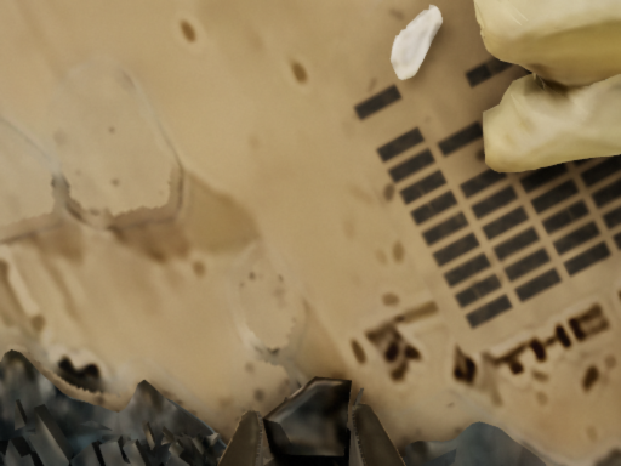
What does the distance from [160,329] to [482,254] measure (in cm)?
8.0

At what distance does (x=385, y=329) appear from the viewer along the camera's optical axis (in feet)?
0.346

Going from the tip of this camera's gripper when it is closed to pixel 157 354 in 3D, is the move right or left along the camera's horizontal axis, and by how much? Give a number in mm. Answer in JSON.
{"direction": "left", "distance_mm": 37}

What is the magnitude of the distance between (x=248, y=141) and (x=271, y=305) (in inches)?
1.56

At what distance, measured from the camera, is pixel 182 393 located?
106 mm

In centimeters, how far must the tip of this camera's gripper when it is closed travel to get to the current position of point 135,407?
4.1

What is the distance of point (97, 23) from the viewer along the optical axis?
4.03 inches

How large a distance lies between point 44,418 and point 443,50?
12.6cm

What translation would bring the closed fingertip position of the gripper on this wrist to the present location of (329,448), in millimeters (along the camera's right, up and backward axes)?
(5, -3, 5)

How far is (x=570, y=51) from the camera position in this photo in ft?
0.226

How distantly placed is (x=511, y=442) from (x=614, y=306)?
0.041 m

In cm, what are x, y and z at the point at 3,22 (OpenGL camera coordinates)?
(-7.3, 5.0, -10.2)

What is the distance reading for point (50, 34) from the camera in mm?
102

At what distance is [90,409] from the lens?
10.4cm

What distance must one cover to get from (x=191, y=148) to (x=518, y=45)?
7.1 centimetres

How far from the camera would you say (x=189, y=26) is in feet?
0.336

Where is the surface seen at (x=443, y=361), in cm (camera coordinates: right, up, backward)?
(3.2, -3.1, -10.6)

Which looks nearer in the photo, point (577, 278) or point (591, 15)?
point (591, 15)

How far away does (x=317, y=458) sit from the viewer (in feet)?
0.340

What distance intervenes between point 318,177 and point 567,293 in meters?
0.066

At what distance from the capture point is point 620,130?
0.075 m

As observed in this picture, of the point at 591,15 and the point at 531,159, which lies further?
the point at 531,159

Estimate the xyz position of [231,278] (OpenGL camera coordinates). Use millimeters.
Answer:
(-19, -11, -105)
